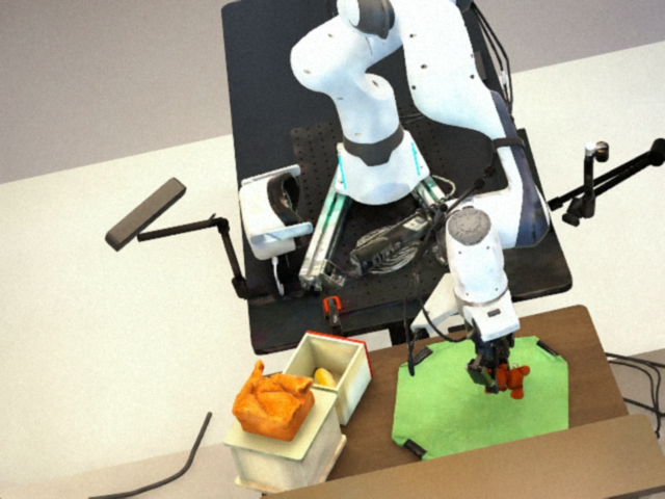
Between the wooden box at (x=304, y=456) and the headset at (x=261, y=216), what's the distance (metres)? 0.56
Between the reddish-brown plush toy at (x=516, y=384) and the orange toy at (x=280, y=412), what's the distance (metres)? 0.41
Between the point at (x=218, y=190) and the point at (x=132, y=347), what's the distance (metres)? 0.64
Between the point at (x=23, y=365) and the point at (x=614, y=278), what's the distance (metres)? 1.52
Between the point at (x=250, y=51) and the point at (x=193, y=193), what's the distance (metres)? 0.94
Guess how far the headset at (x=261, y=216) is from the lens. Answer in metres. 2.95
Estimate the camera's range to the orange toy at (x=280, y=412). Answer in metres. 2.56
